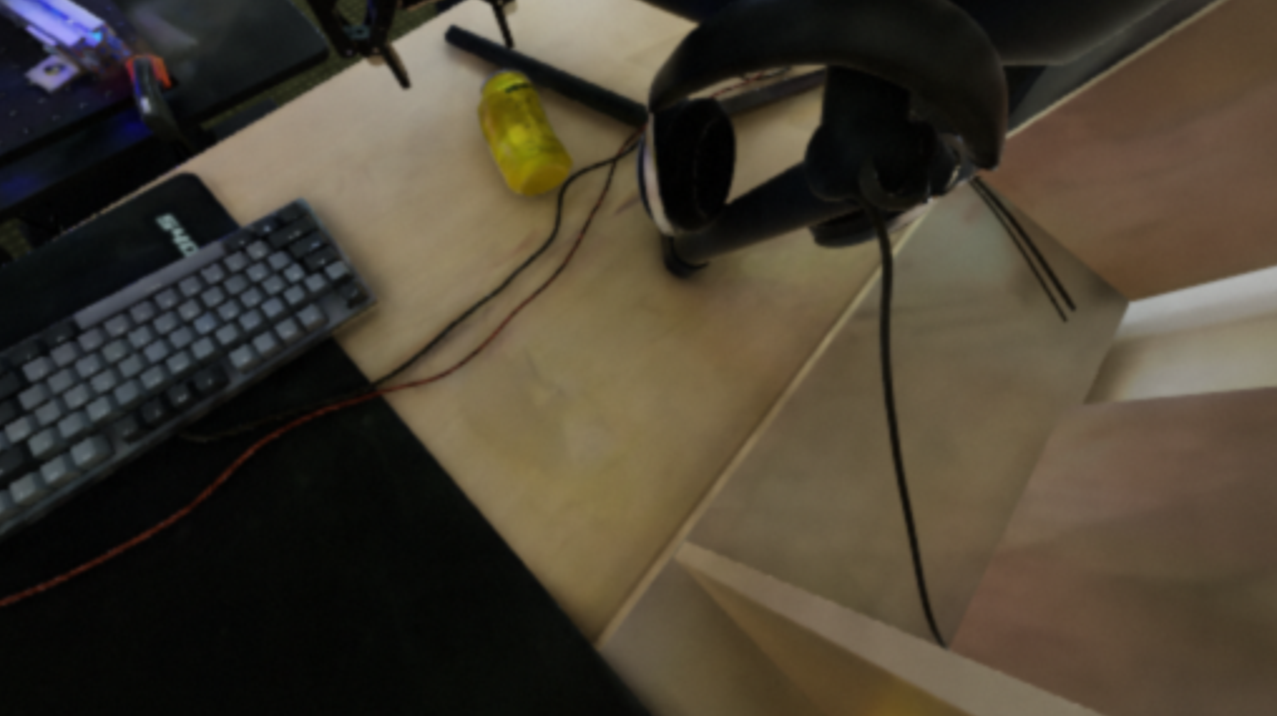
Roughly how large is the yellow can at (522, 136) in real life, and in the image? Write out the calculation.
True size ≈ 12.9 cm
Edges: (491, 75), (549, 190)
Size in pixels = √((549 − 491)² + (190 − 75)²) = 129 px
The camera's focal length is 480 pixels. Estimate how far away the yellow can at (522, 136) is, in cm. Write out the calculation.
Depth = focal length × true size ÷ size in pixels = 480 × 12.9 ÷ 129 = 48.0 cm
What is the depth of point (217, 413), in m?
0.404
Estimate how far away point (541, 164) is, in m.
0.467
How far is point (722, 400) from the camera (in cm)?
48.0
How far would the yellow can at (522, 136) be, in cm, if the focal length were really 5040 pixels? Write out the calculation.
Depth = focal length × true size ÷ size in pixels = 5040 × 12.9 ÷ 129 = 504.0 cm
